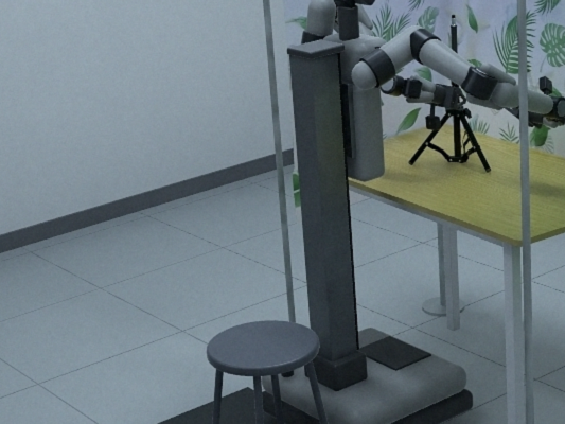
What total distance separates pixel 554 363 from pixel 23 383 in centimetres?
182.1

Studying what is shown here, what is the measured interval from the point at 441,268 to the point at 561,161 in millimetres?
906

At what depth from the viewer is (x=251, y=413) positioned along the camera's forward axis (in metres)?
4.582

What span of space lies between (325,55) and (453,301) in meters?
1.388

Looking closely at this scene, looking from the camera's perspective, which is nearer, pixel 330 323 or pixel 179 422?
pixel 330 323

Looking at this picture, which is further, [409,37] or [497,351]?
[497,351]

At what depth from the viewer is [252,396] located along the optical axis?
4.695 m

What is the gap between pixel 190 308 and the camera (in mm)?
5439

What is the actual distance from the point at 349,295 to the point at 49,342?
1487 mm

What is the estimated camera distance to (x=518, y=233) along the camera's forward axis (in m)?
3.864

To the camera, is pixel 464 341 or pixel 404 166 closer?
pixel 404 166

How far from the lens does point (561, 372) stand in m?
4.693

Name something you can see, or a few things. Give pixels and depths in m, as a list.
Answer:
- black tripod stand [459,115]: 4.413 m
- stool [277,339]: 4.007 m

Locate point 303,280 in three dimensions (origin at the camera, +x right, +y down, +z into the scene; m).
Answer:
(0.084, 0.271, 5.623)

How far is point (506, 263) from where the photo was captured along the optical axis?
12.897 feet

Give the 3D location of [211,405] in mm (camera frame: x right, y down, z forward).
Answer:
(-233, 634, 4660)

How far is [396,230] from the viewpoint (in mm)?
6071

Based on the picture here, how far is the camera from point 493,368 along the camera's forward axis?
476.1 cm
